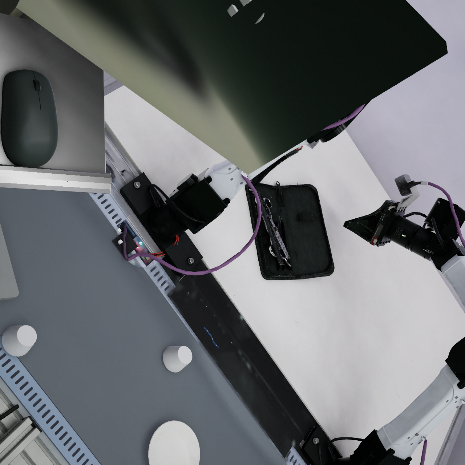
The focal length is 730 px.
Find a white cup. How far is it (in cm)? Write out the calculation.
Location: (174, 357)
Opposite edges: (163, 359), (191, 359)
Size in the image = 191 - 163 = 28 px
Physical size: about 5.0 cm
Depth = focal length * physical size / size in the image = 730 * 5.0 / 28 = 130.4 cm
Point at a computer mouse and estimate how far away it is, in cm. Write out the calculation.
Location: (26, 91)
Opposite edges: (29, 69), (29, 166)
Size in the image = 166 - 69 = 97 px
Physical size: about 10.8 cm
Depth = focal length * physical size / size in the image = 730 * 10.8 / 97 = 81.3 cm
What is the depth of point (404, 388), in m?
1.735
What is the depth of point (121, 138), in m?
1.400
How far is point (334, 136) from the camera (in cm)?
122.4
